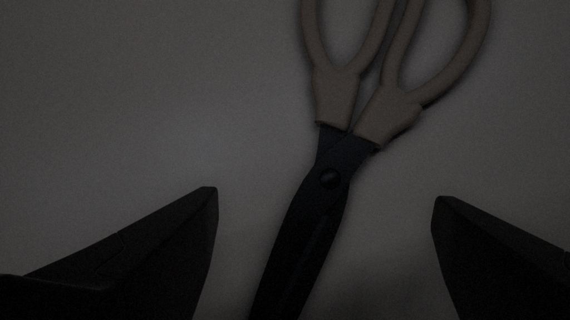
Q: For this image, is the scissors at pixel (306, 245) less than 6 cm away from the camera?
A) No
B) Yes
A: A
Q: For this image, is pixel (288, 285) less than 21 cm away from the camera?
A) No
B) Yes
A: B
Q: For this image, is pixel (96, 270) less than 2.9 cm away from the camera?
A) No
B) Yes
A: A
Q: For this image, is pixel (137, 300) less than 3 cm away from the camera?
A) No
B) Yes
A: A
